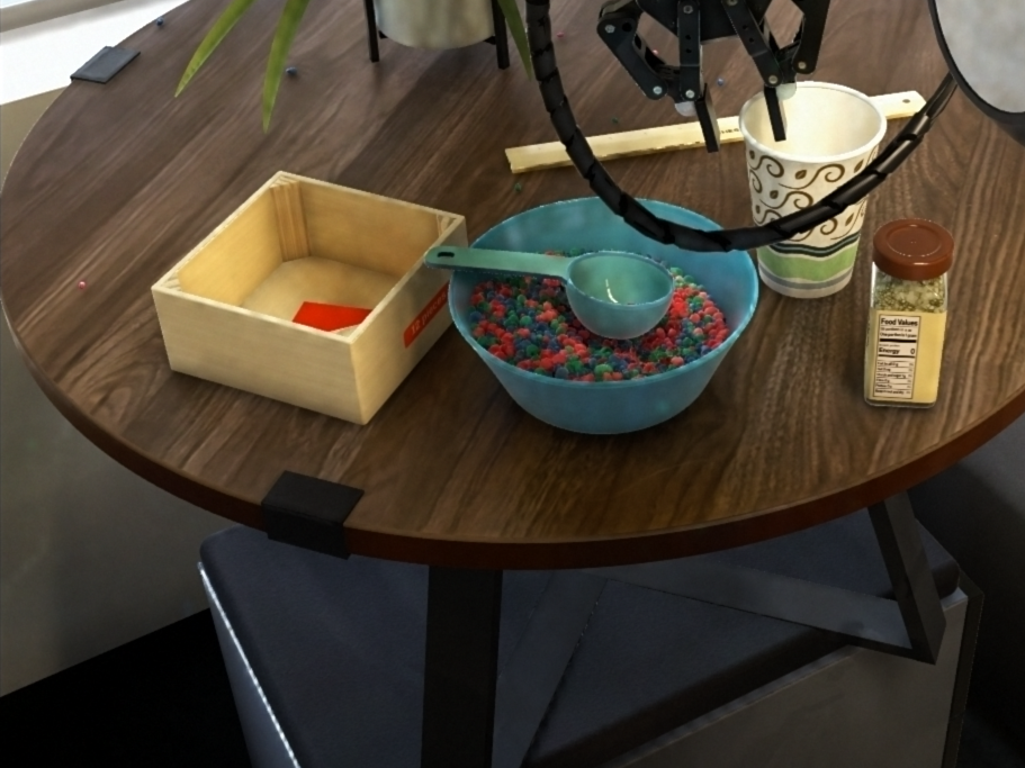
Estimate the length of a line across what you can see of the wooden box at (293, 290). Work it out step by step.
True size ≈ 15.8 cm
Edges: (179, 262), (446, 328)
Size in the image = √((446 − 179)² + (328 − 262)²) = 275 px
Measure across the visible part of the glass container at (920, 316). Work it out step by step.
True size ≈ 4.3 cm
Edges: (866, 333), (943, 339)
Size in the image = √((943 − 866)² + (339 − 333)²) = 77 px
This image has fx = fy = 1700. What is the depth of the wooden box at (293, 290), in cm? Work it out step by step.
Distance from the camera = focal length × true size ÷ size in the image = 1700 × 15.8 ÷ 275 = 97.7 cm
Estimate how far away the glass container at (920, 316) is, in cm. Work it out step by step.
Distance from the camera = focal length × true size ÷ size in the image = 1700 × 4.3 ÷ 77 = 94.9 cm
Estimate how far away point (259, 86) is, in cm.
125.6
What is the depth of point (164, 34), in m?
1.316
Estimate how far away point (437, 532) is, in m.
0.897
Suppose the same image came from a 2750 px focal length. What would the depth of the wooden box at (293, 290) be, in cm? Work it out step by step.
Distance from the camera = focal length × true size ÷ size in the image = 2750 × 15.8 ÷ 275 = 158.0 cm
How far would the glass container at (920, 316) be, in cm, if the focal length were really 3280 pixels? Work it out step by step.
Distance from the camera = focal length × true size ÷ size in the image = 3280 × 4.3 ÷ 77 = 183.2 cm
